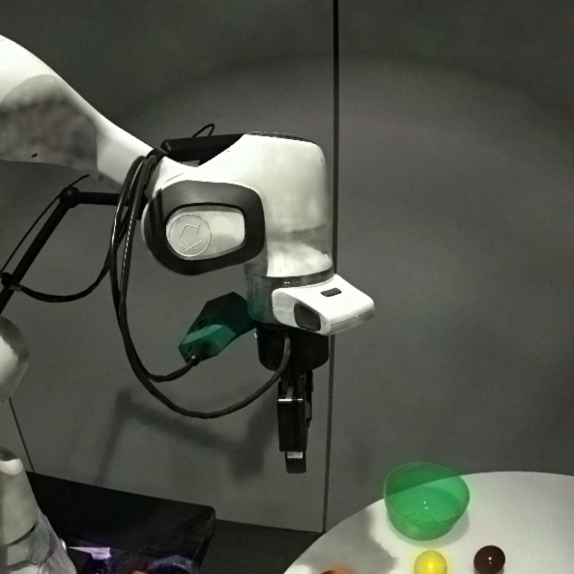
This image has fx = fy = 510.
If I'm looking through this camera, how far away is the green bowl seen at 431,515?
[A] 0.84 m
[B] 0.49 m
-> [A]
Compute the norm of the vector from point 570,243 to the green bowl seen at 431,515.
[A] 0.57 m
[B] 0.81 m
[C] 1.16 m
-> [B]
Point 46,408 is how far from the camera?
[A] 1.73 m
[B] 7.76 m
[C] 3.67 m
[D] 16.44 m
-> [A]
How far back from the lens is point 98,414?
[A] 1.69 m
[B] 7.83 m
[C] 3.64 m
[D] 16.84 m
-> [A]
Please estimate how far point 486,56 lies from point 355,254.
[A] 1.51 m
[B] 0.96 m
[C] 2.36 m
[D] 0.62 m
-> [D]
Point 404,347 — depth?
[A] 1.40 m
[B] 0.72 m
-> [A]
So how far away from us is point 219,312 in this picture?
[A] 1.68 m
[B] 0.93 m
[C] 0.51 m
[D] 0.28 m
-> [C]
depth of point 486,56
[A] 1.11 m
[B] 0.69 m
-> [A]
